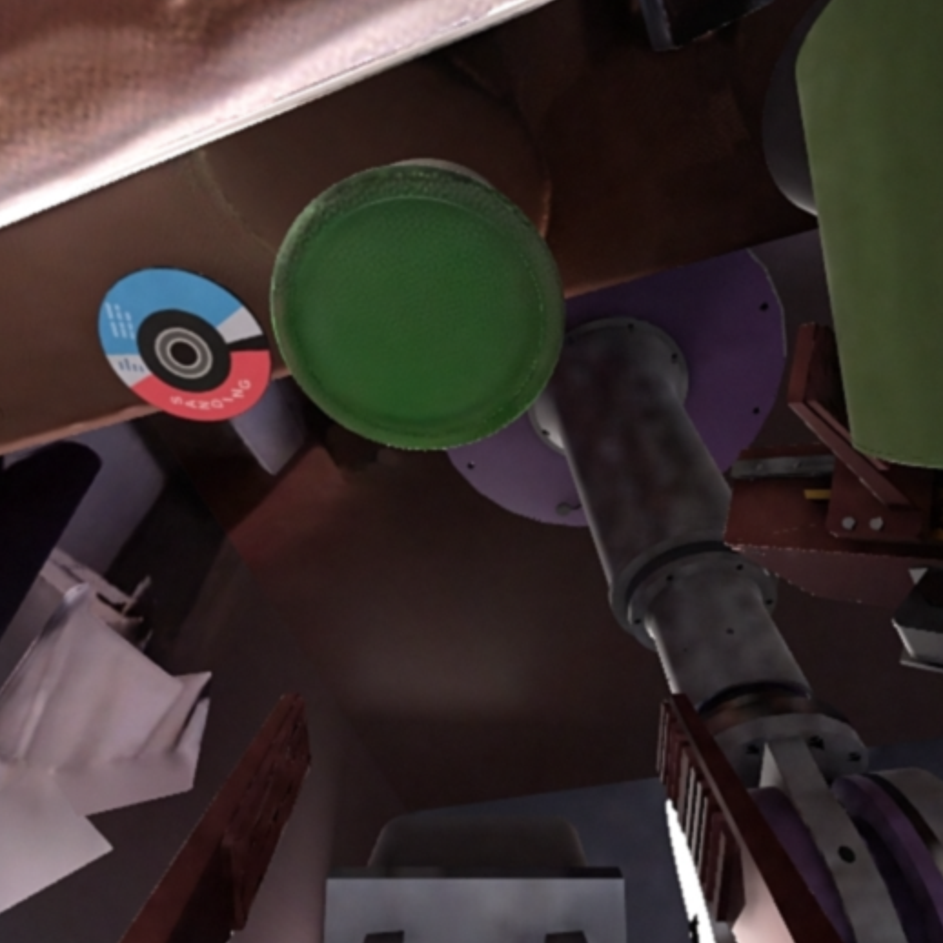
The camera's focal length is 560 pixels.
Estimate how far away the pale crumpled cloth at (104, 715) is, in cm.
55.2
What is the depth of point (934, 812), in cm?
31.3
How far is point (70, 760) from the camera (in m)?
0.52
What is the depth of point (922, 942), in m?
0.30
